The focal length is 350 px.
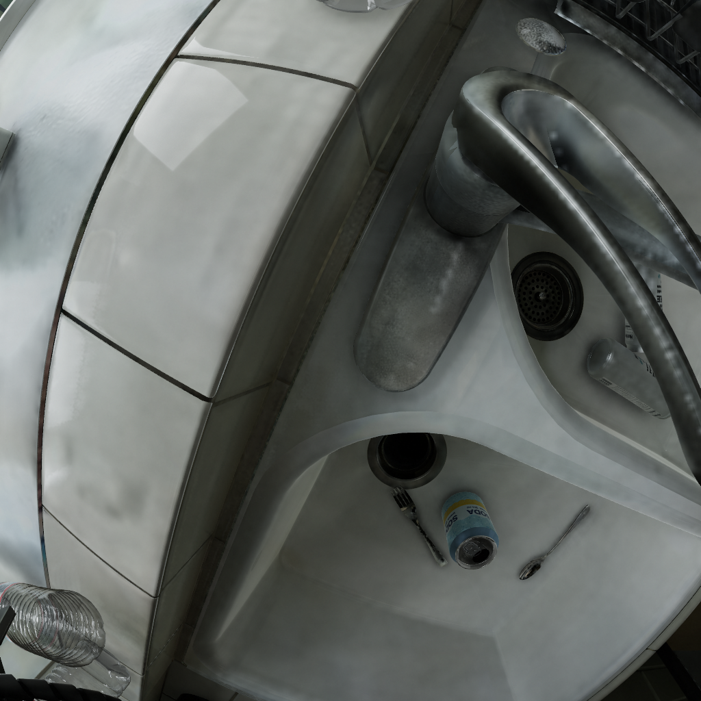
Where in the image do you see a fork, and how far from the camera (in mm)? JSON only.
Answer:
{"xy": [408, 509], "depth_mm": 496}

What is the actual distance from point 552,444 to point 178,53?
1.131ft

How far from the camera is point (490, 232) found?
0.195 m

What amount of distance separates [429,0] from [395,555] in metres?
0.656

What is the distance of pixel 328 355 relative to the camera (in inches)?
8.95

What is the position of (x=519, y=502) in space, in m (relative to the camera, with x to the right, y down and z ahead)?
(0.266, 0.238, 0.477)

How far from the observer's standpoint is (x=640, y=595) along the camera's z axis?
279 mm

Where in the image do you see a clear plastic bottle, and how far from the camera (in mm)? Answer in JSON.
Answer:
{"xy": [54, 621], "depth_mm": 130}

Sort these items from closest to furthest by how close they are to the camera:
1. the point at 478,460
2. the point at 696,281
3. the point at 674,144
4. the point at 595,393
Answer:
the point at 696,281 < the point at 674,144 < the point at 595,393 < the point at 478,460

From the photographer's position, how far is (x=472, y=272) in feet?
0.652

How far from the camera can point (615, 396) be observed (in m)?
0.397

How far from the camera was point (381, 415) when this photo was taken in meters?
0.228

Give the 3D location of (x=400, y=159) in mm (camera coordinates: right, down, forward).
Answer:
(33, -127, 210)

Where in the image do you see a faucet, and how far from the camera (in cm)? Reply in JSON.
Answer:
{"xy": [432, 247], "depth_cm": 19.9}

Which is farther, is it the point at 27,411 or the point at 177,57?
the point at 27,411

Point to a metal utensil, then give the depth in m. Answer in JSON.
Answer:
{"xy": [537, 562], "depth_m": 0.477}

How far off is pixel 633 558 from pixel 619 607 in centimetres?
7.5

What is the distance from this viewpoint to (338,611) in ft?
1.527

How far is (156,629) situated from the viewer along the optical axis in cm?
18.5

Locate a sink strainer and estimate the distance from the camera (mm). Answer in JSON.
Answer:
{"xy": [547, 298], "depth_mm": 424}

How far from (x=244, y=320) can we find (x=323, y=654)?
49.6 cm

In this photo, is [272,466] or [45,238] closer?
[45,238]
